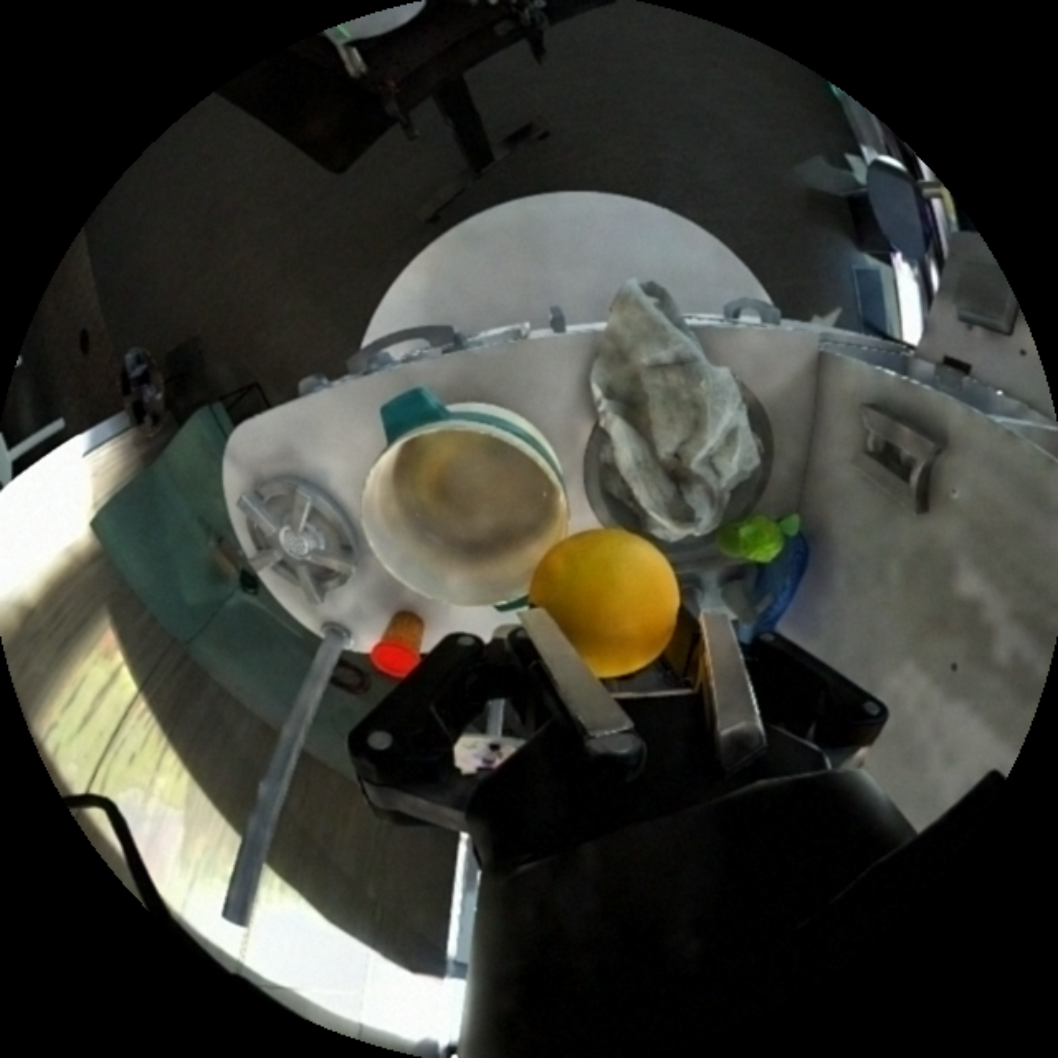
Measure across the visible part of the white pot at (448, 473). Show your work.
Real span ≈ 12.1 cm
Edges: (365, 479), (568, 525)
Span in the image = √((568 - 365)² + (525 - 479)²) = 208 px
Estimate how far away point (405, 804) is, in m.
0.06
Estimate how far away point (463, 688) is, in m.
0.11
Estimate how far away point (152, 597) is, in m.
1.05
